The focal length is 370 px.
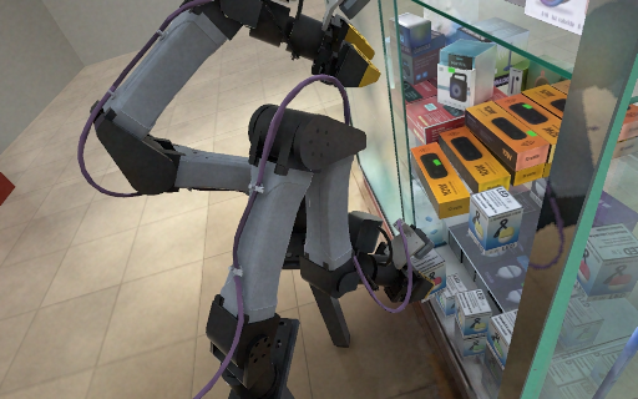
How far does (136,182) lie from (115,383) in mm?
977

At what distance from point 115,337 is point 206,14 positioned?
1.25m

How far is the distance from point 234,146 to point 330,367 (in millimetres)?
1451

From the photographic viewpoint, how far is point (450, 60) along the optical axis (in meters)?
0.83

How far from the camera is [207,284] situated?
138.1 centimetres

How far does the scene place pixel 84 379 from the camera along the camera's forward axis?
1.20 metres

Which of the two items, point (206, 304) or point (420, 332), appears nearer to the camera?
point (420, 332)

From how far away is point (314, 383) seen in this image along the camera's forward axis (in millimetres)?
1016

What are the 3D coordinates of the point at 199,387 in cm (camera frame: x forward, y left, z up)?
(108.5, 35.3, -55.7)

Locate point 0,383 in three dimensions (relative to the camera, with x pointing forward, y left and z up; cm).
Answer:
(126.1, 109.8, -63.4)

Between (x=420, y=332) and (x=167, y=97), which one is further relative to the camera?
(x=420, y=332)

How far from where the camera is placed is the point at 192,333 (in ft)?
4.04

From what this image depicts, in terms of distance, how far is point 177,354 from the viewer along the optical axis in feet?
3.89

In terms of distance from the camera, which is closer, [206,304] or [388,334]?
[388,334]

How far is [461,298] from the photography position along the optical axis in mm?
795

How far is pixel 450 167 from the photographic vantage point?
760 mm

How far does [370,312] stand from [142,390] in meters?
0.74
